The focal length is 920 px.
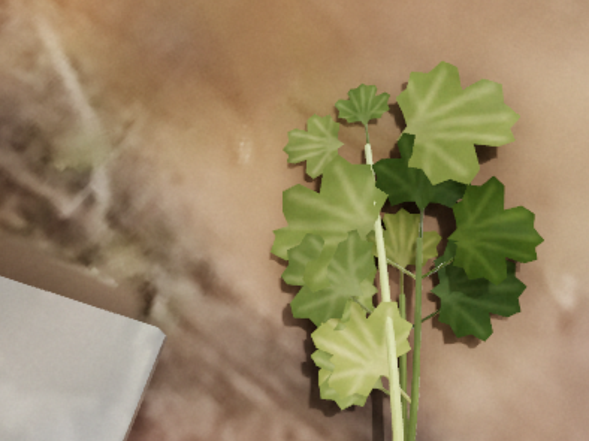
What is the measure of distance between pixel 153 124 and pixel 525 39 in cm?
8.1

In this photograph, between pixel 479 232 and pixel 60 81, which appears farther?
pixel 60 81

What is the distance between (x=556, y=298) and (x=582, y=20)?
2.38 inches

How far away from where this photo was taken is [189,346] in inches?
7.16

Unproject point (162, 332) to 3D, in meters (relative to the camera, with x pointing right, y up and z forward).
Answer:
(-0.025, -0.021, 0.177)

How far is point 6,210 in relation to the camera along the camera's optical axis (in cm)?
19.5

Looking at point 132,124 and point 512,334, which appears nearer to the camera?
point 512,334

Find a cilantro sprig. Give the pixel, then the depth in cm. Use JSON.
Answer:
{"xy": [328, 219], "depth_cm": 18.3}

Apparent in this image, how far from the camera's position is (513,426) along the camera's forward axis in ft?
0.560

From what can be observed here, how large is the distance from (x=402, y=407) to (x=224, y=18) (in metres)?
0.092

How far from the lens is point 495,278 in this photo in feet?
0.559

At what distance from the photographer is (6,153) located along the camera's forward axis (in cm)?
19.9

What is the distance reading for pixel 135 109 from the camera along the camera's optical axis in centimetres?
19.9

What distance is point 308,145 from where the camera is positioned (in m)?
0.191

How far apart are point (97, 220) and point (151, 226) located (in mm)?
11

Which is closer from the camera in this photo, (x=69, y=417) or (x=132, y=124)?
(x=69, y=417)

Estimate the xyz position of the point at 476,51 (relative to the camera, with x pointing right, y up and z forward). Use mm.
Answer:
(38, 36, 195)

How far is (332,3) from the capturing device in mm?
201
